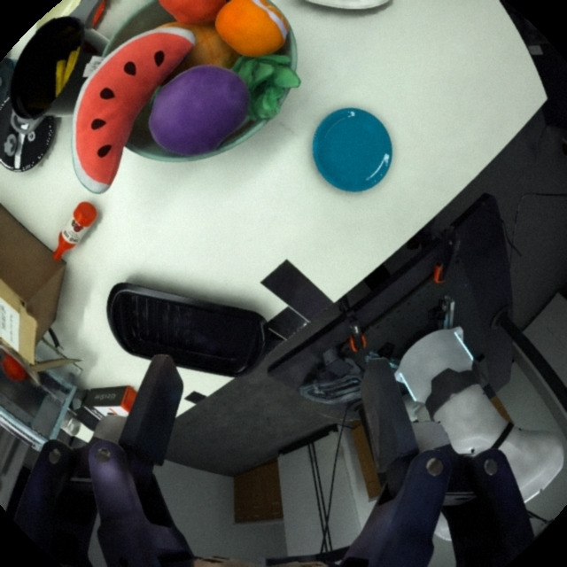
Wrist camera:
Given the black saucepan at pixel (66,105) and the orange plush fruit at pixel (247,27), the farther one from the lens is the black saucepan.
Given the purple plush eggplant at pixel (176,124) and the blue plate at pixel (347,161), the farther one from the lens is the blue plate.
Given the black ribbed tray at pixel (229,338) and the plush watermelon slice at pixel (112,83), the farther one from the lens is the black ribbed tray.
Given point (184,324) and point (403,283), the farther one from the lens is point (403,283).
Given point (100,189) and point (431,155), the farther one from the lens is point (431,155).
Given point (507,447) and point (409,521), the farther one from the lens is point (507,447).
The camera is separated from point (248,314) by 33 centimeters.
